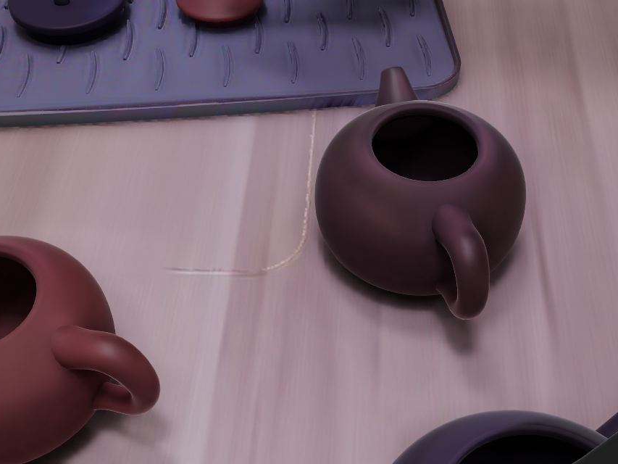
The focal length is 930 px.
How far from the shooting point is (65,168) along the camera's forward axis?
1.337 feet

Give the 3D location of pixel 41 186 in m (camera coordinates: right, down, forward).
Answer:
(-0.116, -0.020, 0.400)

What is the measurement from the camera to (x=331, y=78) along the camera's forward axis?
0.439m

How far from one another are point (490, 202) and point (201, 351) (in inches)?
4.66

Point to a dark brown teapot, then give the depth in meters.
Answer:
(437,179), 0.394 meters

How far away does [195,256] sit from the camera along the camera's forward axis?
0.373 m

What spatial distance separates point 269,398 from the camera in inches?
12.94

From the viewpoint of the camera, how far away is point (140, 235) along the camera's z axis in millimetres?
381

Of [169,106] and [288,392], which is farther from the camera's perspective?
[169,106]

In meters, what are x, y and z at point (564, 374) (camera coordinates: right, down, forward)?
(0.092, 0.051, 0.335)

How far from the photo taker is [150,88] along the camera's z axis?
0.435 metres

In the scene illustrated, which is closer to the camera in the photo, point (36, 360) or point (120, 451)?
point (36, 360)

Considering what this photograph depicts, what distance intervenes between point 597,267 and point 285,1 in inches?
8.47

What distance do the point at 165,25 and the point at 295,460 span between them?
25.0cm

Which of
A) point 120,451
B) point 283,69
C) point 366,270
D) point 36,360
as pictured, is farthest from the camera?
point 283,69

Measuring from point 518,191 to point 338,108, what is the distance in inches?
4.75

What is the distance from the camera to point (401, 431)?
1.050 ft

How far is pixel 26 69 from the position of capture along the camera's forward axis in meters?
0.444
